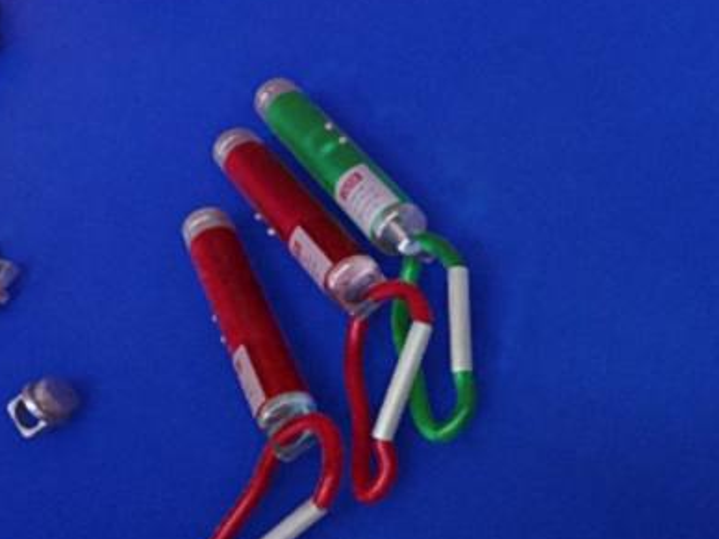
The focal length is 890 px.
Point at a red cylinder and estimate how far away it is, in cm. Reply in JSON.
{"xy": [340, 254], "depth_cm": 19.4}
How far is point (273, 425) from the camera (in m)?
0.19
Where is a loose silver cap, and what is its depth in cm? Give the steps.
Pixel: (56, 395)
Edge pixels: (31, 383), (56, 425)
Apparent span = sqrt((56 - 31)**2 + (425 - 383)**2) = 49 px
Actual span ~ 1.2 cm
Depth = focal length * actual span / apparent span = 890 * 1.2 / 49 = 21.8 cm
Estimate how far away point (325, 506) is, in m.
0.18
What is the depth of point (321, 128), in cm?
21.4
